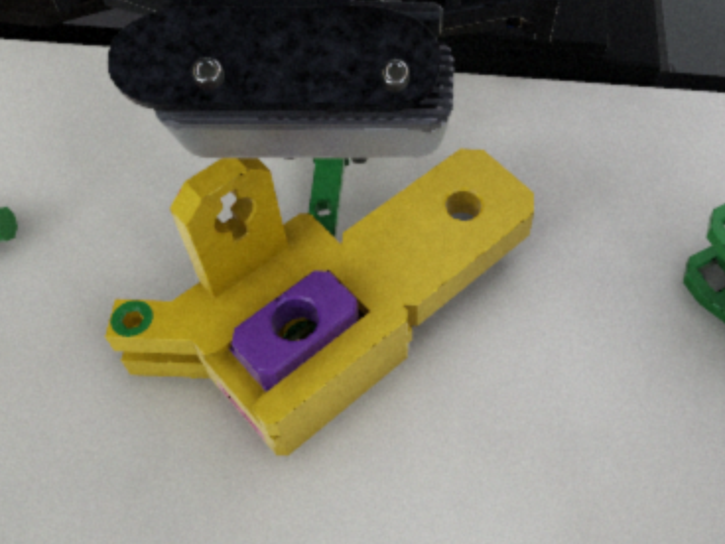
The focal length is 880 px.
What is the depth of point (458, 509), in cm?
32.7
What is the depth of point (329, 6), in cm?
21.9
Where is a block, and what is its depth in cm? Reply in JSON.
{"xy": [333, 300], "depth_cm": 32.1}
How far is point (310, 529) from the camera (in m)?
0.319
